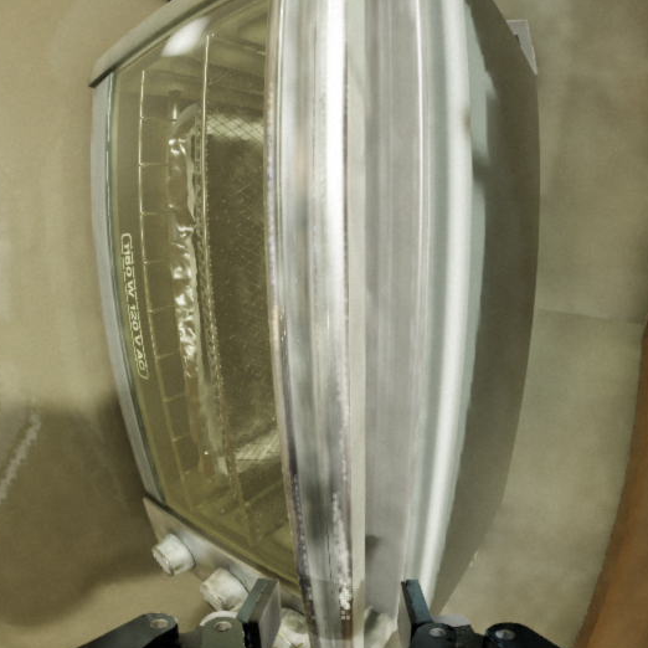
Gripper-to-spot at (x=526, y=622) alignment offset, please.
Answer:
22.3 cm to the right and 21.7 cm down
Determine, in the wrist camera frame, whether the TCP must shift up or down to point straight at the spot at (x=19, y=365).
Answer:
up
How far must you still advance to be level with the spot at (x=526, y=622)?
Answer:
28.1 cm
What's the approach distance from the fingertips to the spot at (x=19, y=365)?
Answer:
7.4 cm
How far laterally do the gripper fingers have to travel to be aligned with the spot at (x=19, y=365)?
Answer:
25.0 cm to the left
